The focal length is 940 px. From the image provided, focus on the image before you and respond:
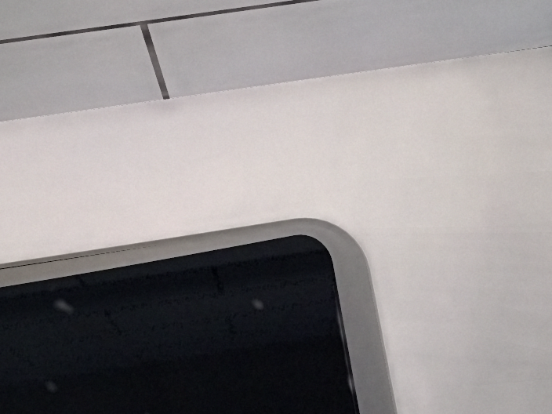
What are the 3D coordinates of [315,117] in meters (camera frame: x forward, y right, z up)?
(0.230, 0.010, 0.022)

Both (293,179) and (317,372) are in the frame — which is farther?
(293,179)

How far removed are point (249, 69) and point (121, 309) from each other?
0.211 feet

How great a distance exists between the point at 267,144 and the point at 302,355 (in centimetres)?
5.3

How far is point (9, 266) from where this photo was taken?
0.700 ft

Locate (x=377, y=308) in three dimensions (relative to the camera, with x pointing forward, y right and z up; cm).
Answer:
(21.0, 2.3, -2.3)

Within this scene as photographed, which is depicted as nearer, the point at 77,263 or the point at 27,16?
the point at 27,16

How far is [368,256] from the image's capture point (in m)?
0.216

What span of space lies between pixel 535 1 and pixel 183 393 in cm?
11.9

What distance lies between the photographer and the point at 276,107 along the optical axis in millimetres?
231

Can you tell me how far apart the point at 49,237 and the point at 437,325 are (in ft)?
0.301

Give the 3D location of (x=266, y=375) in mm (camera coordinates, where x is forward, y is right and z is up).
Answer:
(203, -2, -37)

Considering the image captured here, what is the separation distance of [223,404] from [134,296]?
0.031m

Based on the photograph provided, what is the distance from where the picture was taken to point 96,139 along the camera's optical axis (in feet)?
0.751

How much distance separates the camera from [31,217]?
222 mm

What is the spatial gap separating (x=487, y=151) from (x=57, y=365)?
11.1 centimetres

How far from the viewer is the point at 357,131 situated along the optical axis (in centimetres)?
22.8

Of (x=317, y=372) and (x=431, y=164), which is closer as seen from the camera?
(x=317, y=372)

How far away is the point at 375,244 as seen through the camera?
217 mm

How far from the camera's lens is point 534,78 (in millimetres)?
232

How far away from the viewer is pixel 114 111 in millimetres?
231
